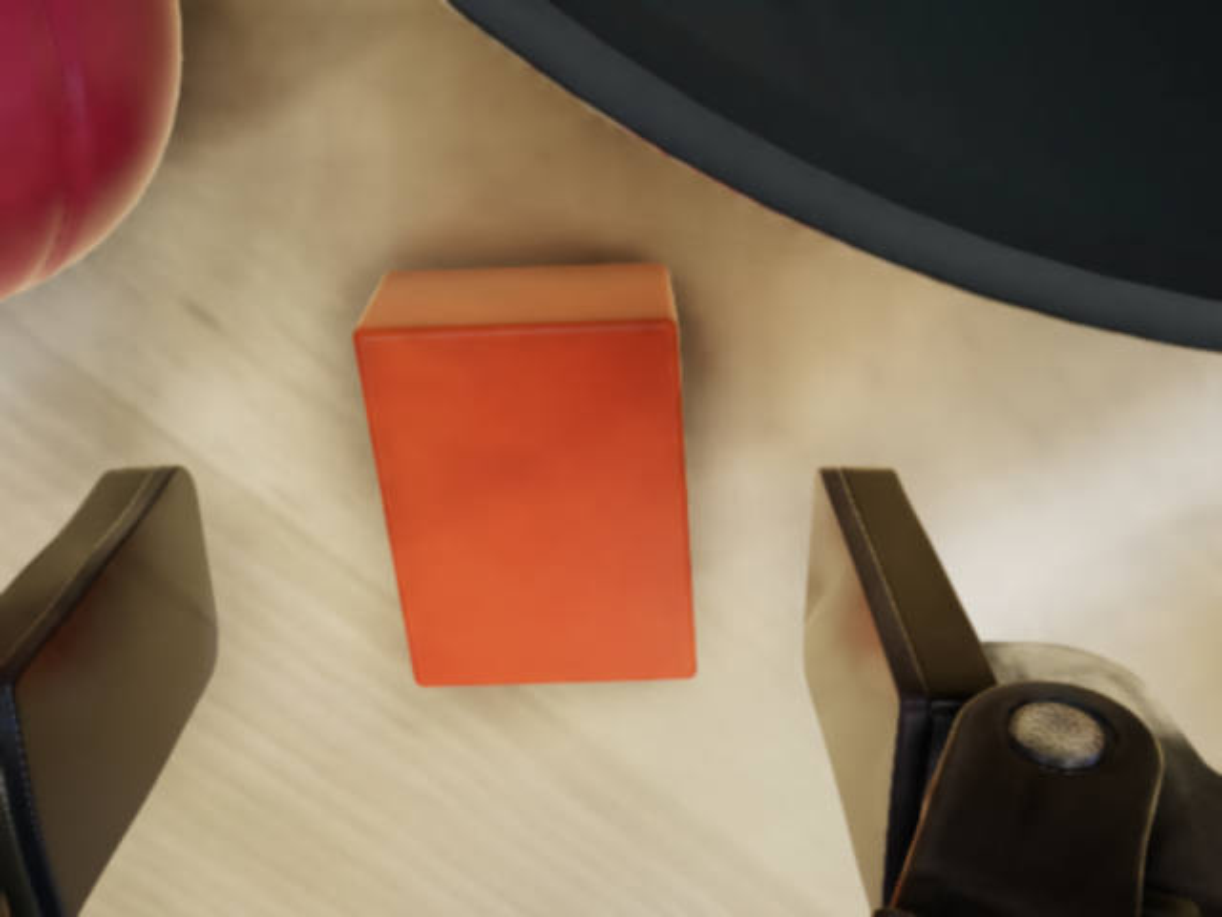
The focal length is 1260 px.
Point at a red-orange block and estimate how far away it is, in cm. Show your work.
Pixel: (527, 583)
Opposite edges: (512, 267), (535, 683)
Apparent span = √((535 − 512)² + (683 − 267)²) = 417 px
Actual span ≈ 4.1 cm
Distance = focal length × actual span / apparent span = 1260 × 4.1 / 417 = 12.4 cm
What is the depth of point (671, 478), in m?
0.12
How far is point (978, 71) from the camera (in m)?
0.08
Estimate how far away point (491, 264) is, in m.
0.13
